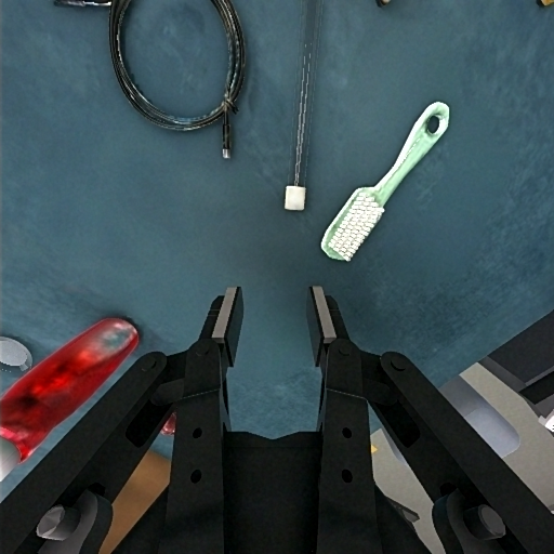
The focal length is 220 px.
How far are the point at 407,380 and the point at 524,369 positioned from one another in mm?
466

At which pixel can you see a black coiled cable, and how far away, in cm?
[122,81], 17.7 cm

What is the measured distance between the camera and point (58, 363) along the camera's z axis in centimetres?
18.4

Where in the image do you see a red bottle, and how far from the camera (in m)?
[88, 353], 0.202 m

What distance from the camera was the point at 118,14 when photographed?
0.162 metres

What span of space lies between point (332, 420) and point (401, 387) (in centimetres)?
2.9

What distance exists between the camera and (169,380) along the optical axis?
0.081 meters

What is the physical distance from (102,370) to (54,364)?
35 millimetres

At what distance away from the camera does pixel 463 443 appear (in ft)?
0.200

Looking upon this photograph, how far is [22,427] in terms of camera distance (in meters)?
0.145

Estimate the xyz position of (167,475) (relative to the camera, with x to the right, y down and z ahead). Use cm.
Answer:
(-17.0, 30.8, 34.0)

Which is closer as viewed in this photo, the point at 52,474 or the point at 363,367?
the point at 52,474

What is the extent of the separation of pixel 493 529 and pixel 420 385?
3.2cm

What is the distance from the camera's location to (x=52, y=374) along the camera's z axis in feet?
0.572

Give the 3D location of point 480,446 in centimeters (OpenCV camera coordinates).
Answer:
(5.6, 4.7, 6.0)

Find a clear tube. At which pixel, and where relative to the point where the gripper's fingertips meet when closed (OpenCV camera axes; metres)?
(298, 135), offset (0.019, -0.138, 0.066)

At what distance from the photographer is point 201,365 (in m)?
0.080

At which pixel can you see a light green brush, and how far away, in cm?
(366, 219), 21.5 cm

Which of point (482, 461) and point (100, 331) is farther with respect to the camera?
point (100, 331)

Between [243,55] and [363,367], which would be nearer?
[363,367]

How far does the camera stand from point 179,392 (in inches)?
3.37
